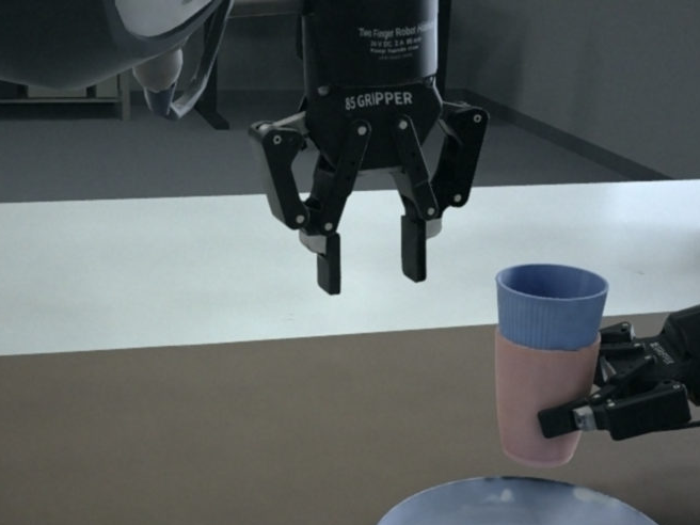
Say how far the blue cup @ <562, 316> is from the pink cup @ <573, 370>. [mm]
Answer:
approximately 46 mm
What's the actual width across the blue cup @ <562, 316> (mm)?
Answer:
approximately 77 mm
